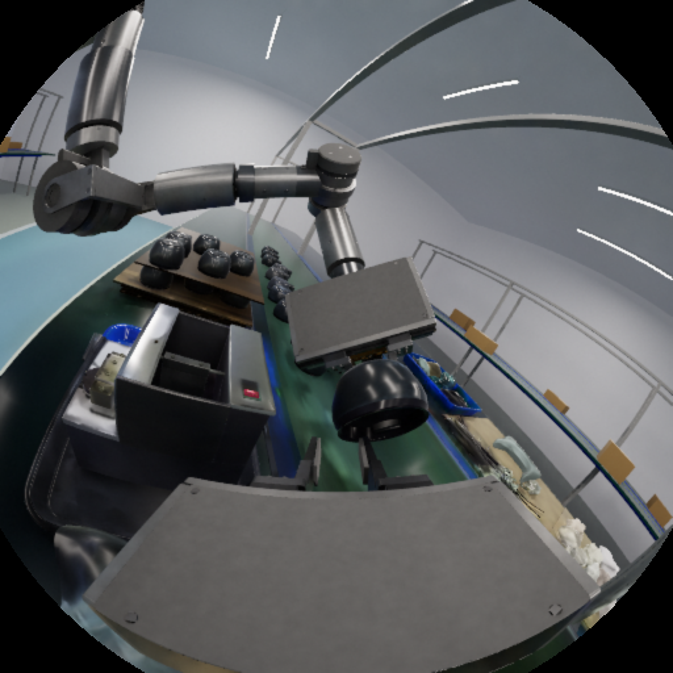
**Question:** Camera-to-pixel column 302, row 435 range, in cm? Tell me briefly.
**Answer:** Approximately 40.3 cm.

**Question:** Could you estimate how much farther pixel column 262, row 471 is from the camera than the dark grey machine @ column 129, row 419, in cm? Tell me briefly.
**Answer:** About 15.3 cm.

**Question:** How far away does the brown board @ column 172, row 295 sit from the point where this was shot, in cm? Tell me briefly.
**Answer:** It's about 48.5 cm away.

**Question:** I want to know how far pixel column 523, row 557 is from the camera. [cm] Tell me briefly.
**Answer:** 4.9 cm.

